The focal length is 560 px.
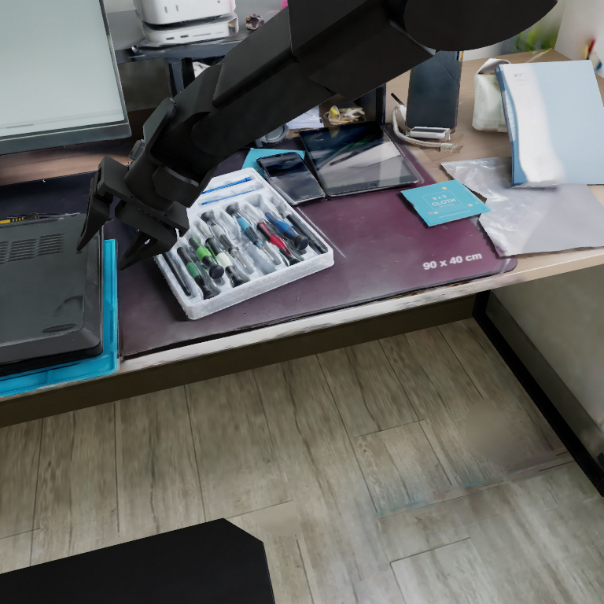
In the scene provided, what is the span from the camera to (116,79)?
2.466ft

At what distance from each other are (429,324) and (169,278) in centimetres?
114.8

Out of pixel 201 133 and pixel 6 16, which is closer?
pixel 201 133

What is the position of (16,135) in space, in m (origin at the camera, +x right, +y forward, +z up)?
(-0.377, 0.737, 0.219)

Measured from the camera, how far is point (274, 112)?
0.473 metres

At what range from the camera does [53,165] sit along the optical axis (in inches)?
35.33

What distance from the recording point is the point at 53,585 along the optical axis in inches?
36.69

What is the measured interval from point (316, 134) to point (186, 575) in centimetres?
76.3

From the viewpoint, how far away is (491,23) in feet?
1.228

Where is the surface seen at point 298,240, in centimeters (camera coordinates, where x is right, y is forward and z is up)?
(-0.4, 66.9, 7.4)

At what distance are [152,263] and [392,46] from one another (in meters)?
0.420

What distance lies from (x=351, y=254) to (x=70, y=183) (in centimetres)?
45.7

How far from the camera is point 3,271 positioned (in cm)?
64.4

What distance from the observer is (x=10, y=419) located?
1.462 m

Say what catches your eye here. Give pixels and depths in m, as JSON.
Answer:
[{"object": "blue mat", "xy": [91, 370], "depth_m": 0.573}, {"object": "plastic bag", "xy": [520, 221], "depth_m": 0.726}, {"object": "black tablet", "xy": [350, 172], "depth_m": 0.825}]

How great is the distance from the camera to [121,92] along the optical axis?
0.756 m

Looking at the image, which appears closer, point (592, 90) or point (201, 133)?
point (201, 133)

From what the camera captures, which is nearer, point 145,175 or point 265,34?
point 265,34
